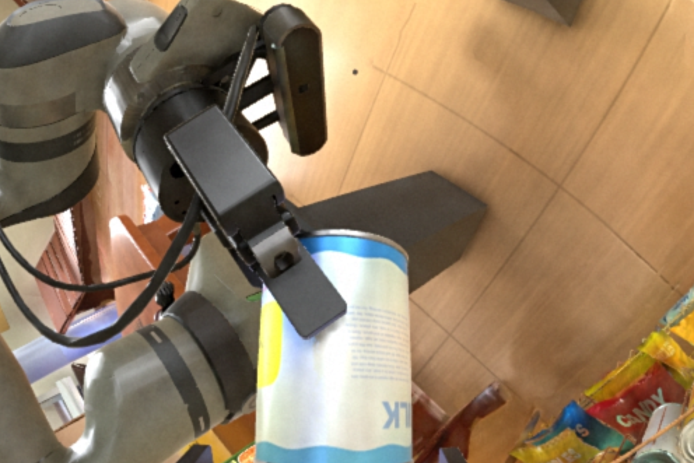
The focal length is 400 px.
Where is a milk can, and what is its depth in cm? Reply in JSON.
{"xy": [363, 410], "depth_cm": 15.1}
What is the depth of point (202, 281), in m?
0.367
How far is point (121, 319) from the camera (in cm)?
15.4
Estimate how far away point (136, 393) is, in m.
0.264
